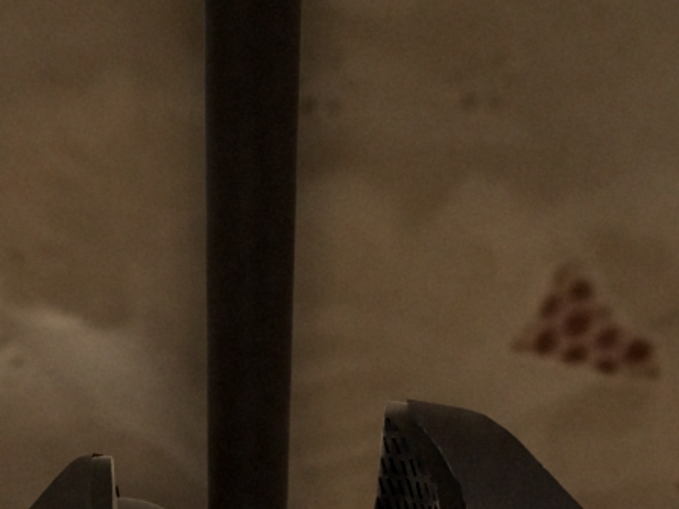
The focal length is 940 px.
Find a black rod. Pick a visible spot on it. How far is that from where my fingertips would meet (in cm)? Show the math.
Where the fingertips would meet: pixel (246, 471), depth ~ 13.1 cm
Black rod: pixel (268, 17), depth ~ 12.6 cm
Forward = object depth - fingertip depth = 12.6 - 13.1 = -0.5 cm
Right of the fingertips ~ 0.3 cm
Down from the fingertips ~ -6.2 cm
Straight-line distance = sqrt(forward**2 + right**2 + down**2) = sqrt((-0.5)**2 + 0.3**2 + (-6.2)**2) = 6.2 cm
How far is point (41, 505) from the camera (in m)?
0.11
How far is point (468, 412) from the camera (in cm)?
10.1
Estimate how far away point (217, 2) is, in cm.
12.6
